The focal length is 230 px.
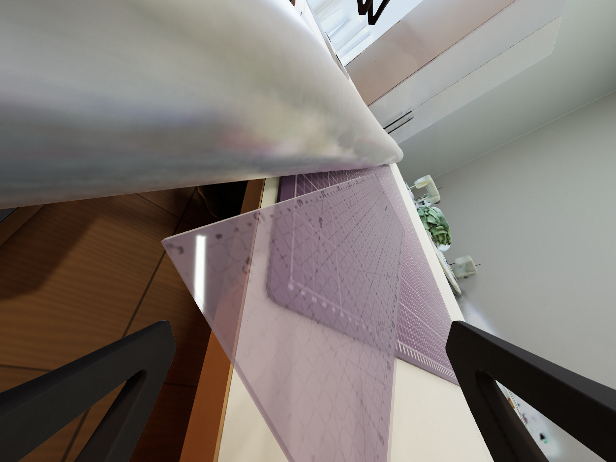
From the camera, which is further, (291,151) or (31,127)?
(291,151)

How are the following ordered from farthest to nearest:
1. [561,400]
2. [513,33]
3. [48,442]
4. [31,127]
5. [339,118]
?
[513,33]
[48,442]
[339,118]
[561,400]
[31,127]

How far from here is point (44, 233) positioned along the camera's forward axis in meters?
0.67

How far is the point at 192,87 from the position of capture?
37 mm

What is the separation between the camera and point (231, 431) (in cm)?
7.2

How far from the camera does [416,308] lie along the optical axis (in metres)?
0.32

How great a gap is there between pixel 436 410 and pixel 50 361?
862 mm

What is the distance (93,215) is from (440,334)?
41.08 inches

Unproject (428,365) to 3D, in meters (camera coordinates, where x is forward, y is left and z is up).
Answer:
(0.257, -0.135, -0.150)

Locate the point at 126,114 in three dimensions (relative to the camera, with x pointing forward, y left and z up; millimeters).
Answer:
(31, 24, 16)

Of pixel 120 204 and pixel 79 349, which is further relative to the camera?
pixel 120 204

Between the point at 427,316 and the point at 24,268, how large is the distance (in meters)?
0.96

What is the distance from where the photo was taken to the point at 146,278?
832mm

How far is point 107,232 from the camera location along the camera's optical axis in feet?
2.60

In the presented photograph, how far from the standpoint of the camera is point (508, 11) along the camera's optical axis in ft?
3.77

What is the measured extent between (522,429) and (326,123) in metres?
0.11

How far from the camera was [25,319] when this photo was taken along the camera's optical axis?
581mm

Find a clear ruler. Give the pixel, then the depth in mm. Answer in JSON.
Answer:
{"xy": [336, 316], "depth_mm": 140}
